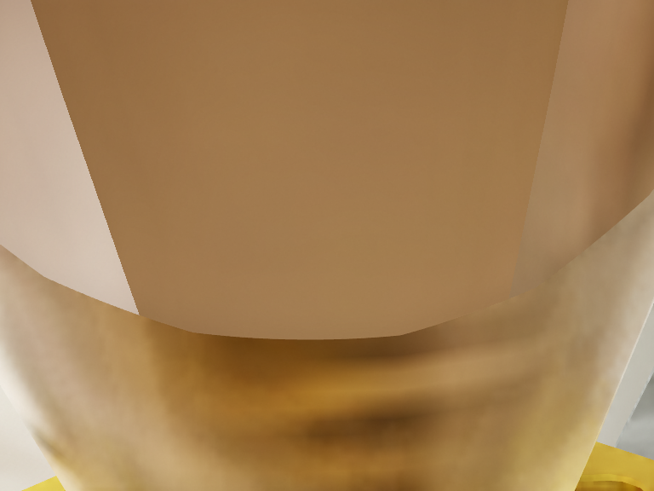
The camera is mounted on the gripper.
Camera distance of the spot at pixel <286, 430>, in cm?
2.1 centimeters.

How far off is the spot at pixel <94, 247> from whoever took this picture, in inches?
1.5 inches.

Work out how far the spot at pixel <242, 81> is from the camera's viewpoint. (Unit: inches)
1.3 inches.

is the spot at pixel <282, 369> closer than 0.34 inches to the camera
No.

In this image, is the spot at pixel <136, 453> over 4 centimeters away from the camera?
No.

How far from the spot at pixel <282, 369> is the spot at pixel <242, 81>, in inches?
0.7 inches.

